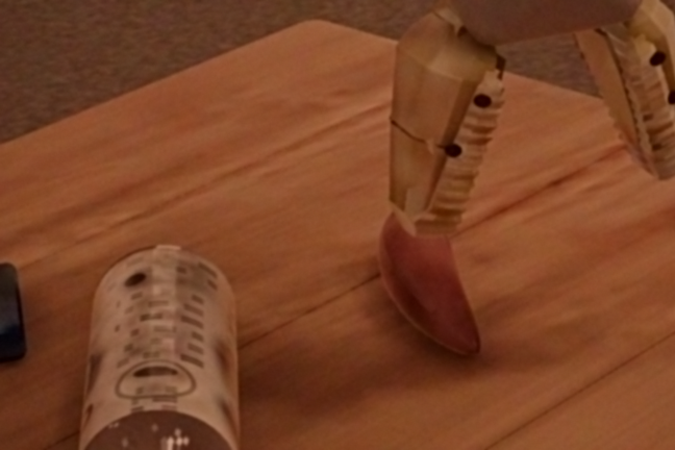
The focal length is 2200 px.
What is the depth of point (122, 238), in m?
1.163
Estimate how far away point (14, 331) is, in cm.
103.9
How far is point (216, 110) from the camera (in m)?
1.314
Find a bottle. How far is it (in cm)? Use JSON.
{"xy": [168, 333], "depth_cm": 92.2}
